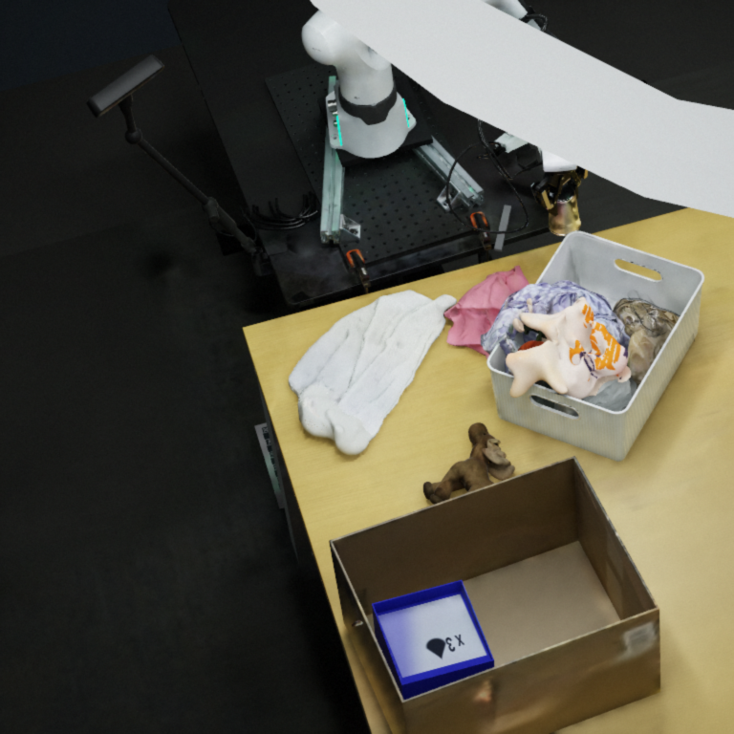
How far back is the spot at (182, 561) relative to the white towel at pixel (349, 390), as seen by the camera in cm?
72

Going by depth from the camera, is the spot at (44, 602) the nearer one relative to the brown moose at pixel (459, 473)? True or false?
false

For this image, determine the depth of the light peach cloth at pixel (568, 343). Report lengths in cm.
450

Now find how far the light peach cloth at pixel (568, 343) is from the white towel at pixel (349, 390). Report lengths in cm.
46

